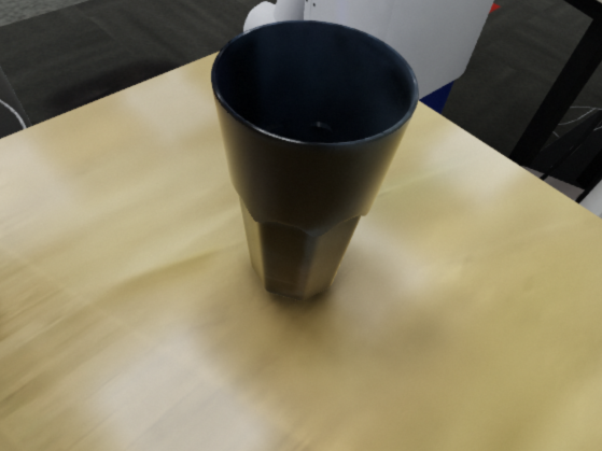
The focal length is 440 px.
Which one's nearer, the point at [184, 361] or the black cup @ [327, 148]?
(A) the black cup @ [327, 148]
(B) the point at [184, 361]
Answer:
A
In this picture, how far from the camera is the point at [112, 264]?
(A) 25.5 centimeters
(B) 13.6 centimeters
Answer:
A
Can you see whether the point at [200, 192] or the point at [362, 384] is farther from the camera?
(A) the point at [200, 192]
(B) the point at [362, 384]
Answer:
A
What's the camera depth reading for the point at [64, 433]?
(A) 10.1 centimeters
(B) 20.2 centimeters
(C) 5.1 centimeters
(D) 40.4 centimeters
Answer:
B
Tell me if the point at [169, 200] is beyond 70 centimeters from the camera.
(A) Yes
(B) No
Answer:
B
